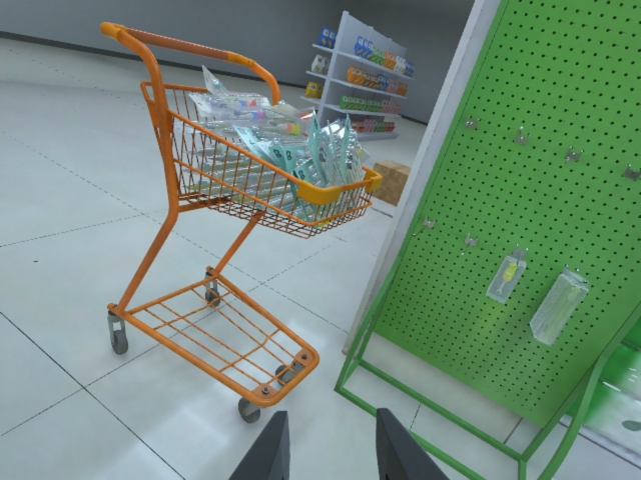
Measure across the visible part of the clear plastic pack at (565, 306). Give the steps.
True size ≈ 18.3 cm
Edge pixels: (543, 343), (582, 278)
Apparent size = sqrt((582 - 543)^2 + (343 - 278)^2) = 76 px
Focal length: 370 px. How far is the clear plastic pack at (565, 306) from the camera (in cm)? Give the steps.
Depth = focal length * true size / apparent size = 370 * 18.3 / 76 = 89.1 cm
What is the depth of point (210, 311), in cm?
143.4
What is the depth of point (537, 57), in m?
0.898
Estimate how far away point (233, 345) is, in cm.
130.8
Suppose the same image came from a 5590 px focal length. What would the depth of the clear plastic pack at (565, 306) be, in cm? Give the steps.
Depth = focal length * true size / apparent size = 5590 * 18.3 / 76 = 1346.0 cm
